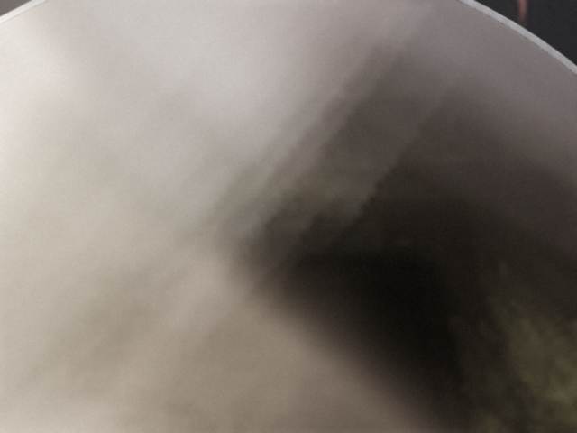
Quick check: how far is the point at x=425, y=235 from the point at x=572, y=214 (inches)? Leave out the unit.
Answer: 0.5
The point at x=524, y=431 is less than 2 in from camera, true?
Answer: yes
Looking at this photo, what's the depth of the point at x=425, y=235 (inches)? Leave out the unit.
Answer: 1.6
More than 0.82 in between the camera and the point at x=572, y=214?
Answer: yes
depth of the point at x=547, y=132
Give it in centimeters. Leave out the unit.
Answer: 4.2
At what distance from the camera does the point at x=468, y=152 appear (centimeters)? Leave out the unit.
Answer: 4.2
